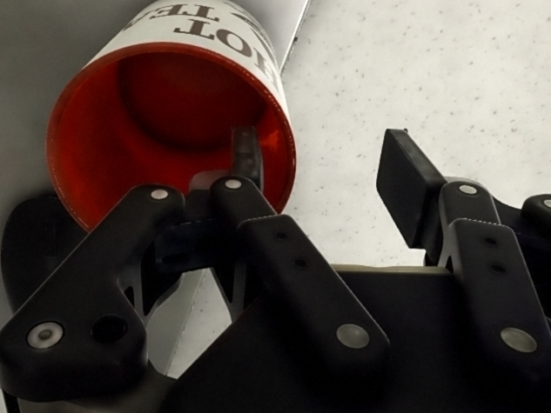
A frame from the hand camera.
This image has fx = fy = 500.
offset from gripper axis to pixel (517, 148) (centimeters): 13.6 right, 4.6 down
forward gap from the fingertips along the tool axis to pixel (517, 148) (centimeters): 10.0
